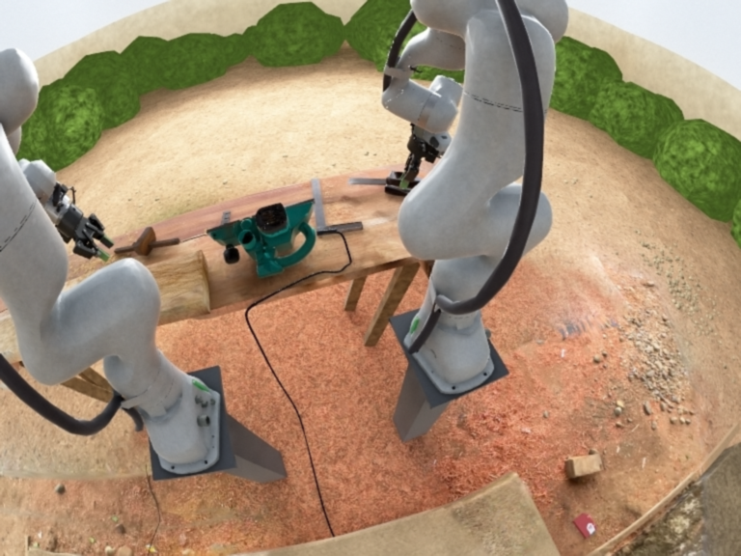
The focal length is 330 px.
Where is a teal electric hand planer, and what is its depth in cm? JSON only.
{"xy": [273, 224], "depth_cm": 75.4}
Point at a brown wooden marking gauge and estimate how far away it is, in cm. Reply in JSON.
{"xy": [149, 239], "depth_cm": 87.9}
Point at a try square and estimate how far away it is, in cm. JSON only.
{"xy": [347, 226], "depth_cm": 95.3}
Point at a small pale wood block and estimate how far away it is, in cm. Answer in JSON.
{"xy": [578, 470], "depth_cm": 102.4}
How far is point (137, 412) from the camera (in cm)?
44.7
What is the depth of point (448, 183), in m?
0.391
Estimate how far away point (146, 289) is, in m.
0.354
